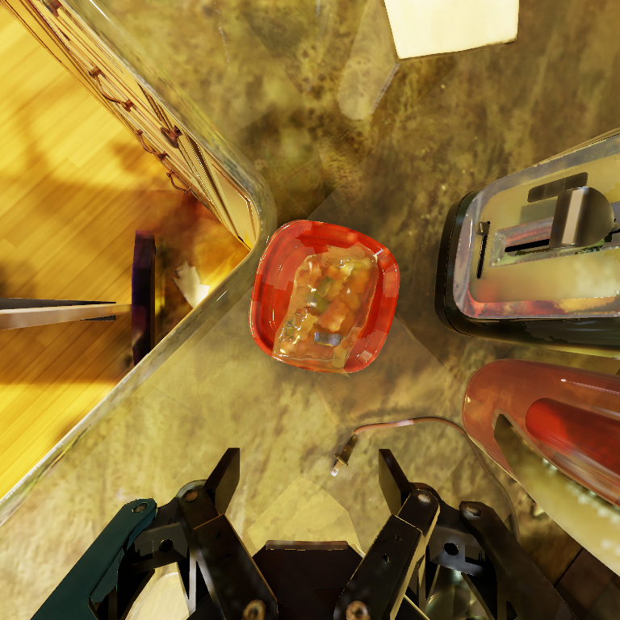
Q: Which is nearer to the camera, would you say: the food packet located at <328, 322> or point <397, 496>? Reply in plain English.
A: Between the food packet located at <328, 322> and point <397, 496>, the one more in the foreground is point <397, 496>.
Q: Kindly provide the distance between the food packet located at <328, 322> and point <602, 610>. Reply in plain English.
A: The straight-line distance between the food packet located at <328, 322> and point <602, 610> is 537 millimetres.
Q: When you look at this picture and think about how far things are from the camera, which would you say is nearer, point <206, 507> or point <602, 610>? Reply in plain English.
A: Between point <602, 610> and point <206, 507>, the nearer to the camera turns out to be point <206, 507>.
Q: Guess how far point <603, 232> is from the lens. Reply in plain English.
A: Point <603, 232> lies at roughly 147 millimetres from the camera.
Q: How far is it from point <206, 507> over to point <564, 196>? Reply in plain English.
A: The straight-line distance between point <206, 507> and point <564, 196> is 261 millimetres.
